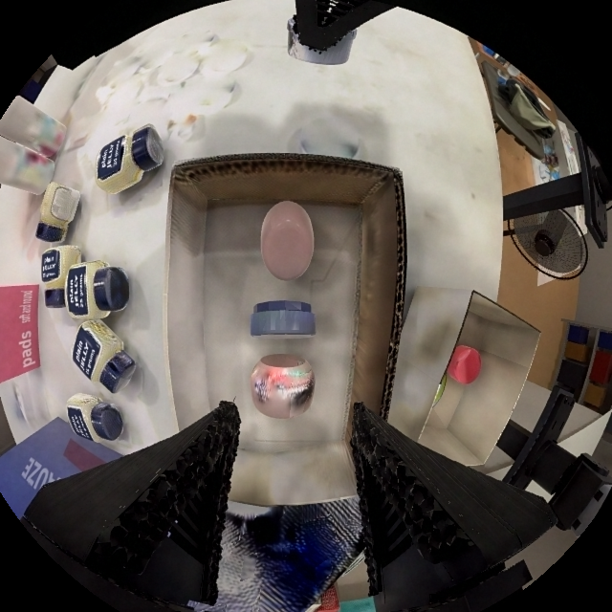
* **the standing fan @ [545, 246] depth from viewpoint:** 63.3 cm
* **distance from the standing fan @ [545, 246] to the spot at pixel [102, 451]:** 130.8 cm
* **the spot at pixel [102, 451] range from camera:** 15.1 cm
* **greater camera distance (the spot at pixel [350, 356], the spot at pixel [298, 386]):** the spot at pixel [350, 356]
* **estimated depth of the spot at pixel [298, 445]:** 17.1 cm
